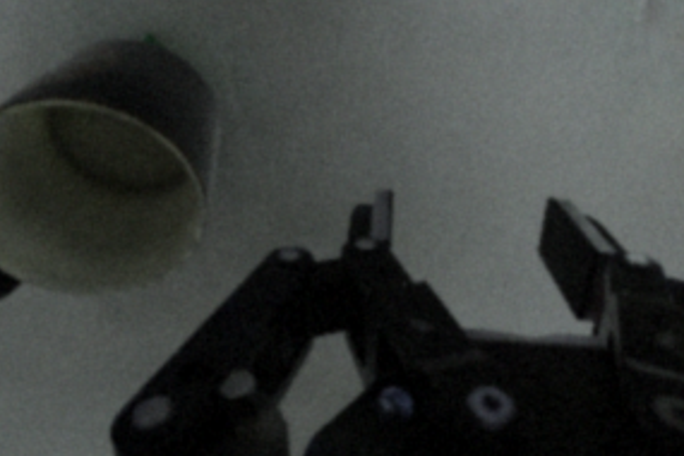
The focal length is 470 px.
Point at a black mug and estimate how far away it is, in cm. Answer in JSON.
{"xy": [102, 176], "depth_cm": 26.0}
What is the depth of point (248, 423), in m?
0.077
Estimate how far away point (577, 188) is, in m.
0.398
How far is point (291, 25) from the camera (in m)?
0.291
